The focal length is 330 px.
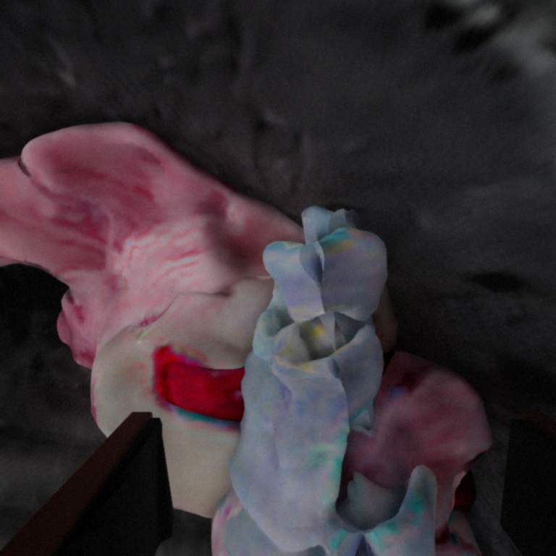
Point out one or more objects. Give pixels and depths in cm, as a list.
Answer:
- light blue garment (293,372): 8.9 cm
- pink garment (174,230): 13.6 cm

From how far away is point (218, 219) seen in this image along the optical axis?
0.141 meters

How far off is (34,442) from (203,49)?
0.200 metres

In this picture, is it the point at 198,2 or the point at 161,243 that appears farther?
the point at 161,243

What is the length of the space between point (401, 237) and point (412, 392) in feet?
0.175

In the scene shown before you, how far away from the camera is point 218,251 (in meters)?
0.137

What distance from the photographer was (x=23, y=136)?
0.143 metres

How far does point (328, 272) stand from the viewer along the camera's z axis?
0.275ft

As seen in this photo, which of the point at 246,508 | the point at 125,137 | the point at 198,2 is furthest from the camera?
the point at 125,137

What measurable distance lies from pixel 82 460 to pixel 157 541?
0.128 meters

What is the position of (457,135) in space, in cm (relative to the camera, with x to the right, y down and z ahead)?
(3.9, -3.1, 7.2)

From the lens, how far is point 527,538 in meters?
0.064

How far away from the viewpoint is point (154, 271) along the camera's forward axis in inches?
5.66

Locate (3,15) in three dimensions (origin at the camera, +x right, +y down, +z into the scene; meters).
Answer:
(-0.080, -0.077, 0.097)

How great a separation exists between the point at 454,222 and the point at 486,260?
1.3cm

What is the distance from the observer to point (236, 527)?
4.33 inches

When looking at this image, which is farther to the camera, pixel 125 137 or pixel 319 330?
pixel 125 137

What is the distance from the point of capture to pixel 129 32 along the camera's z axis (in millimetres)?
95
